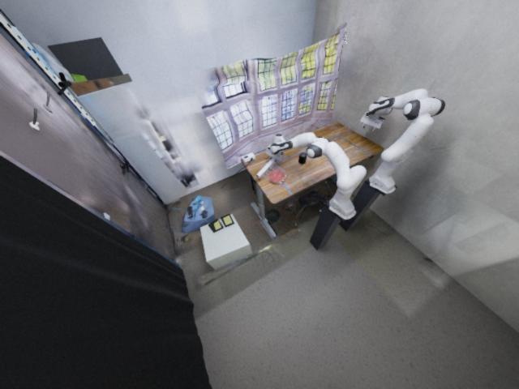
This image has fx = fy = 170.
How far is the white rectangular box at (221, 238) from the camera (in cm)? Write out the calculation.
Real size ~ 54.7 cm
Edge pixels: (214, 220), (232, 261)
Apparent size = sqrt((232 - 214)**2 + (261 - 220)**2) = 45 px
Distance = focal length * real size / apparent size = 170 * 54.7 / 45 = 206.6 cm
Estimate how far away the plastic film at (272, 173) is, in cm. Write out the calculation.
Real size ~ 28.5 cm
Edge pixels: (264, 166), (284, 185)
Apparent size = sqrt((284 - 264)**2 + (185 - 166)**2) = 28 px
Distance = focal length * real size / apparent size = 170 * 28.5 / 28 = 173.0 cm
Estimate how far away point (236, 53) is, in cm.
182.5
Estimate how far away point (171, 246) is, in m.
2.18
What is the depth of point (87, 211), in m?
0.99
